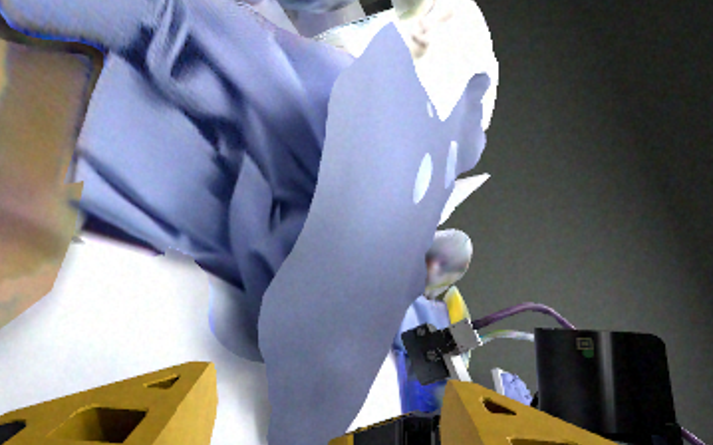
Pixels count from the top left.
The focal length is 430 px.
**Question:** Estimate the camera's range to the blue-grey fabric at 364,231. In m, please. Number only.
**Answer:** 0.369

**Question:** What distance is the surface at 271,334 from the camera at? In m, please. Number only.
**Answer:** 0.285

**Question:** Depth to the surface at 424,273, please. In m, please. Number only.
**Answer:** 0.517

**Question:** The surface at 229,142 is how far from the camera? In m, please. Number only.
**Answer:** 0.318

